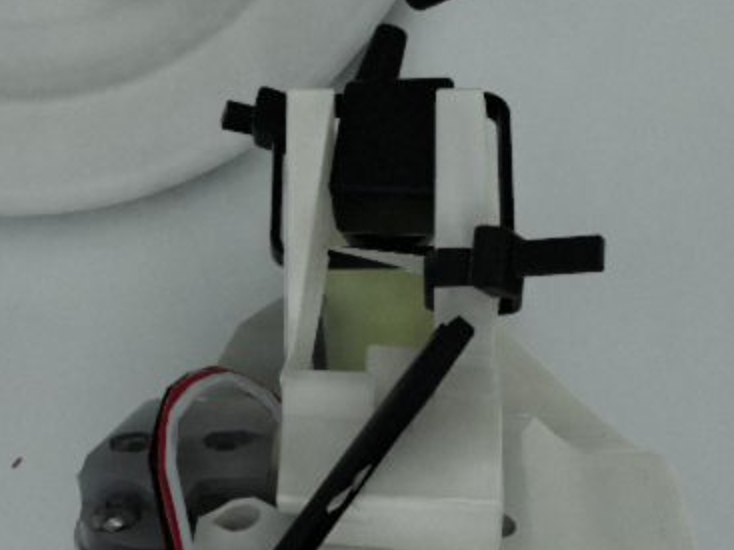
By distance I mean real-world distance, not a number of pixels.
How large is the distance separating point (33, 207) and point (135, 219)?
2.1cm

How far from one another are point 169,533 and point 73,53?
0.165m

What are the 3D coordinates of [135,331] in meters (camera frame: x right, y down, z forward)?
(-0.046, 0.011, 0.271)

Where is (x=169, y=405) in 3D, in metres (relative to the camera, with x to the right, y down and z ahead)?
(-0.019, 0.012, 0.127)

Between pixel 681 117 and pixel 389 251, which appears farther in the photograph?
pixel 681 117

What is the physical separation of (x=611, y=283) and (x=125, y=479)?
151mm

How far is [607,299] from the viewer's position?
267mm

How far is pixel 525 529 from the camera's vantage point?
0.128m

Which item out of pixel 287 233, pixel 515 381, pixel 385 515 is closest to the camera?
pixel 385 515

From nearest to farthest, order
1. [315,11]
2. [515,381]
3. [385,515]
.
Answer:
1. [385,515]
2. [515,381]
3. [315,11]

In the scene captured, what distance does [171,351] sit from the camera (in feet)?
0.890

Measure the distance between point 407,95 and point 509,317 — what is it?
124 millimetres

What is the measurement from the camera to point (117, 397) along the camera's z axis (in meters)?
0.273

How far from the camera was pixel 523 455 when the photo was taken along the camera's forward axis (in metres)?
0.139

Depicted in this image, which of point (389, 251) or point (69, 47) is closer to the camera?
point (389, 251)

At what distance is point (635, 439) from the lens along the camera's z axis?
27.1 centimetres

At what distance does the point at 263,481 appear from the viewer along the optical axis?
13.6 centimetres

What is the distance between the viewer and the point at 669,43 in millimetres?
261

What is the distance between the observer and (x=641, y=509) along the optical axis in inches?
5.65

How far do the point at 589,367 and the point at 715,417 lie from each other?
0.028m

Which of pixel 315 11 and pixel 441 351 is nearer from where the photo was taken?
pixel 441 351

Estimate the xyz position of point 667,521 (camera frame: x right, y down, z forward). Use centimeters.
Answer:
(3.2, 2.6, 14.2)

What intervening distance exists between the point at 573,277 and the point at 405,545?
0.492ft
